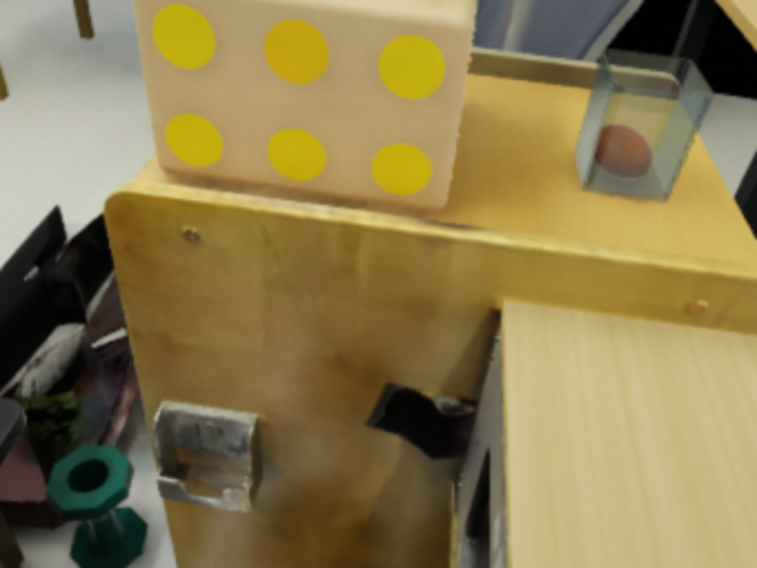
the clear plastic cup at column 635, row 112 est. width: 7 centimetres
